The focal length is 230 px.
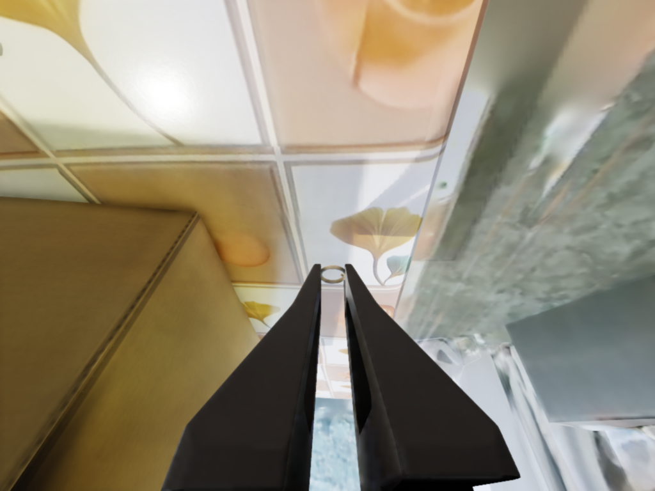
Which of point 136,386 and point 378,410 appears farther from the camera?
point 136,386

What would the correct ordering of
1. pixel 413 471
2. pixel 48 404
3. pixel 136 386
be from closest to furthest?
pixel 413 471
pixel 48 404
pixel 136 386

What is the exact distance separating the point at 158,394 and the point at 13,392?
1.79 inches

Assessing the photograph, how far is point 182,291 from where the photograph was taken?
11.3cm

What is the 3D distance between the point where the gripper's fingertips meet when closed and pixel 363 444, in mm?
64

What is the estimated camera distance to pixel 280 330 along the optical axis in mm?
63

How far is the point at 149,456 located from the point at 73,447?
0.147 ft

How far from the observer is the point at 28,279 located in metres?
0.089

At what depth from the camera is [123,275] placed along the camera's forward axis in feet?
0.306

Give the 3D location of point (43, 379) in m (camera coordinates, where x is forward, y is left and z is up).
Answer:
(0.068, 0.084, -0.040)

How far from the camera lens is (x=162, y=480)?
0.108 meters

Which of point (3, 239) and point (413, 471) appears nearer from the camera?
point (413, 471)

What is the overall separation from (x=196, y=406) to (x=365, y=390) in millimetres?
111

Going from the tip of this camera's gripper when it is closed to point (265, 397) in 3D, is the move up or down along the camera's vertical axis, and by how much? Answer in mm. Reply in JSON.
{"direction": "down", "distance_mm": 17}

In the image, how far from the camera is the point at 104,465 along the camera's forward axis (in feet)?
0.252

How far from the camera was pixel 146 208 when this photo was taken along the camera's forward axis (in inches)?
4.77

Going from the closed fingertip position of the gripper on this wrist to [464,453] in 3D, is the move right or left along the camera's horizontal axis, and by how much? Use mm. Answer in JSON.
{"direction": "right", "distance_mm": 19}

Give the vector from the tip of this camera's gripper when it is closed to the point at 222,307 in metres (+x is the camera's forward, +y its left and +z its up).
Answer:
(0.050, 0.077, -0.031)

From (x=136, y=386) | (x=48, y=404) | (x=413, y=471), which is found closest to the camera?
(x=413, y=471)

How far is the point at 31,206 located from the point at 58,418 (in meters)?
0.117

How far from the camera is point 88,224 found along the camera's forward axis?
111 mm

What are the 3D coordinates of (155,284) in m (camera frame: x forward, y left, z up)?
(0.094, 0.071, -0.016)

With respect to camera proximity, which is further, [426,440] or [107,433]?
[107,433]

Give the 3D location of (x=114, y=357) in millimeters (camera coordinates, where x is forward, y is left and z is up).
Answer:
(78, 72, -38)

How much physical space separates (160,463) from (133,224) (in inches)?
4.46

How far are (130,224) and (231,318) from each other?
9.8 centimetres

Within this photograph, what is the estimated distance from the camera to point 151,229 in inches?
4.38
